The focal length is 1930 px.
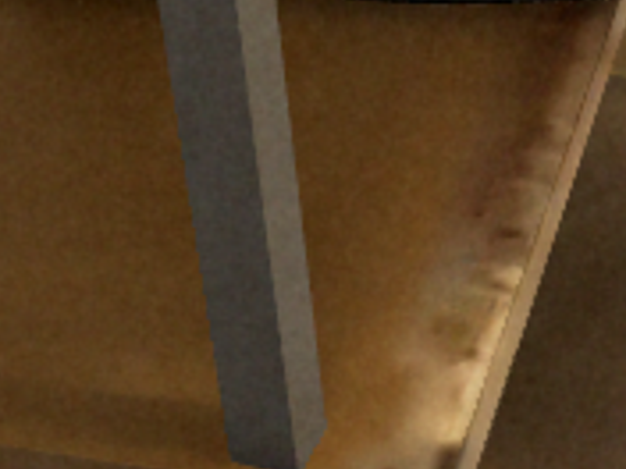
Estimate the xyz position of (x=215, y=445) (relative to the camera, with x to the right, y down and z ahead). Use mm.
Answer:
(-24, 52, 478)

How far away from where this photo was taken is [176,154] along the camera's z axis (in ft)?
1.915

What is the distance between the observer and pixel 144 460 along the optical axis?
476 millimetres

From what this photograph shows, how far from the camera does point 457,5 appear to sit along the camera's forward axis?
0.640m

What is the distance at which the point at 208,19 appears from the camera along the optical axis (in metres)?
0.394

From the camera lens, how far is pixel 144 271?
53.8 cm

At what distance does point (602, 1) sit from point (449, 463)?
0.221 metres

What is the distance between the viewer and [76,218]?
56.1 centimetres

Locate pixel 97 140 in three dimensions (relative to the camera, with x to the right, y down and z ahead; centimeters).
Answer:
(-6.6, -2.9, 59.4)

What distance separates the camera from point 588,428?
0.832 metres

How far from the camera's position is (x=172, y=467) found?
0.473 m

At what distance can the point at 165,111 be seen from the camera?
0.604 metres

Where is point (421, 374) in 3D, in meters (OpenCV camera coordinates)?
(0.027, 0.035, 0.493)
